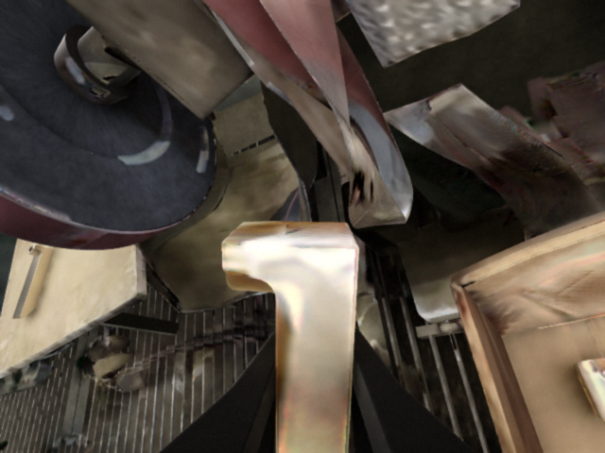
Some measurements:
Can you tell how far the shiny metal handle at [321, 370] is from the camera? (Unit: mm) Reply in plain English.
From where the picture was taken, the shiny metal handle at [321, 370] is about 85 mm away.
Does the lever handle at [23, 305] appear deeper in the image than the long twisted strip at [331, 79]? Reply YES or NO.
YES
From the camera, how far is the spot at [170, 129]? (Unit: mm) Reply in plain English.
By my estimate, the spot at [170, 129] is 402 mm from the camera.
